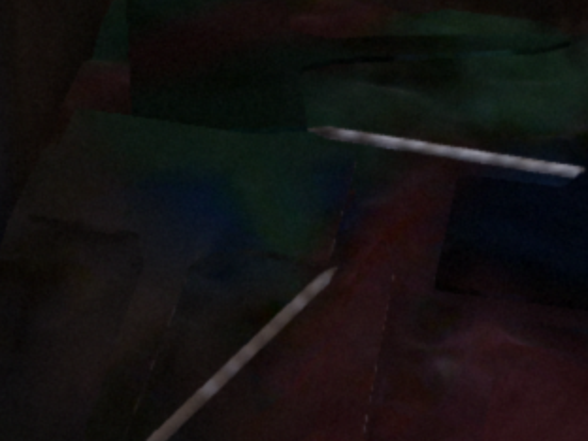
Out of the point at column 325, row 419 and the point at column 534, row 174, the one further from the camera is the point at column 534, row 174.
The range from the camera to the dark blue rectangle at column 530, row 232 is 39.9 cm.
The point at column 423, row 340 has a depth from the camera of 38.0 cm.
The depth of the point at column 449, row 400 is 36.7 cm.
The point at column 247, row 234 appears at a camera distance of 39.6 cm.
The distance between the lens and the point at column 368, row 415 is 36.1 cm.
Measured from the camera, the point at column 130, row 181 is 40.8 cm away.
